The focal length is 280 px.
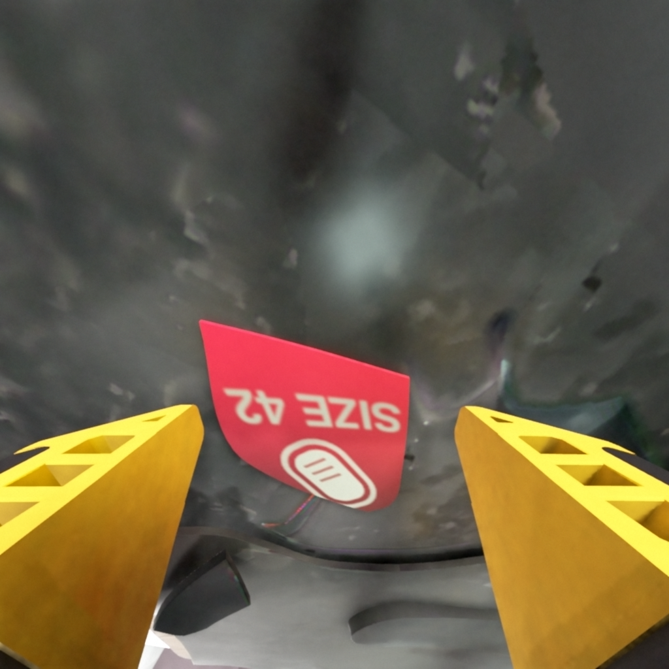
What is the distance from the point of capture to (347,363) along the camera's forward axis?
0.094 meters

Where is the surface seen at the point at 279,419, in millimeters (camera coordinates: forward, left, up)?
(106, 21, -32)

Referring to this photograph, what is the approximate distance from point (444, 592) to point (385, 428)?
14.2 cm

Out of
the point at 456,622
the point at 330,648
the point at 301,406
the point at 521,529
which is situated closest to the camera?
the point at 521,529

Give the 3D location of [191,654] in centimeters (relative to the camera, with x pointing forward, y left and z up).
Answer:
(22.0, 11.2, -25.2)

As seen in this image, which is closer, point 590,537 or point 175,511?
point 590,537

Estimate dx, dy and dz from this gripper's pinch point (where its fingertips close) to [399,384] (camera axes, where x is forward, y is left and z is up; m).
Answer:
(0.003, -0.024, 0.010)

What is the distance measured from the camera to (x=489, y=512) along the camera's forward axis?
75 mm

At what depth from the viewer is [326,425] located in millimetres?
108

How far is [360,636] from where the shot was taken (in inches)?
7.15

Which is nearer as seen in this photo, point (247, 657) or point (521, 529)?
point (521, 529)

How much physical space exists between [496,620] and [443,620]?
36mm

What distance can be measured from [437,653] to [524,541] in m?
0.275

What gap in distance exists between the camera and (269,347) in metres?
0.091

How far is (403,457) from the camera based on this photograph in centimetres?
11.7

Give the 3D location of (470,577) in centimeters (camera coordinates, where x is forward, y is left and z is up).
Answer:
(15.9, -7.7, -13.8)

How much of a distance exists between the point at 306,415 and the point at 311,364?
0.076 feet

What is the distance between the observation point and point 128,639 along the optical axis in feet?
0.198

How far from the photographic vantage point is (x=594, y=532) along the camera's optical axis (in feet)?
0.145

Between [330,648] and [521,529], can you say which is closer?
[521,529]

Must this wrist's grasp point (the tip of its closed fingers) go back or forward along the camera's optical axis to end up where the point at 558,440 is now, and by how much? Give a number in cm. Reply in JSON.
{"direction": "back", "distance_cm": 2.5}

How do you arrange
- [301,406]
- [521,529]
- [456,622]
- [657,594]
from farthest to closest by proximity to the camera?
[456,622], [301,406], [521,529], [657,594]

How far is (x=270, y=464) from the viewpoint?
0.118 m

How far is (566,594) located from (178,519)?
92 mm

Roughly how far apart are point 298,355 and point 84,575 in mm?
65

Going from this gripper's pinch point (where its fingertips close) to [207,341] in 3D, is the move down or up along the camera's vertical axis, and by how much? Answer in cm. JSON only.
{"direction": "up", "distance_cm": 2.5}

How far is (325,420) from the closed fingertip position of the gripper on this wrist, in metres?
0.013
